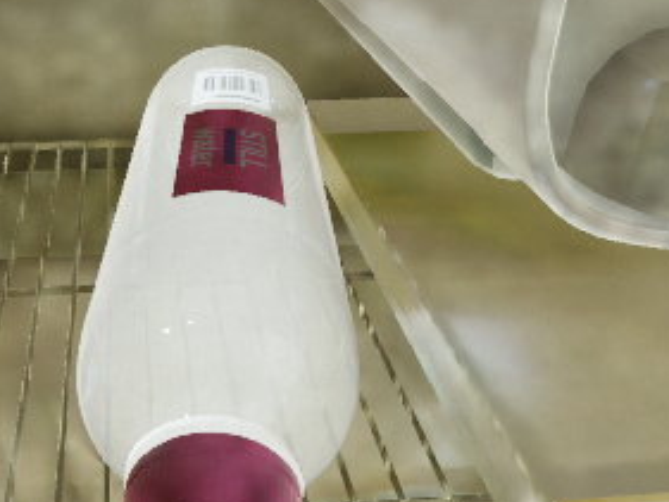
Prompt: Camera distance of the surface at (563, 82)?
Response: Looks like 14.4 centimetres.

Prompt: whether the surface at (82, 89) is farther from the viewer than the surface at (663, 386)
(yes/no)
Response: yes

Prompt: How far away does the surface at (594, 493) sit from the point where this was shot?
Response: I'd estimate 18.0 centimetres.

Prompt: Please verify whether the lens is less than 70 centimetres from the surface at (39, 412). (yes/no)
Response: yes

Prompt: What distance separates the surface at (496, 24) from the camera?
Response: 12.6 centimetres.

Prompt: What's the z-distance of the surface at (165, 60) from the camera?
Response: Roughly 33.6 centimetres.

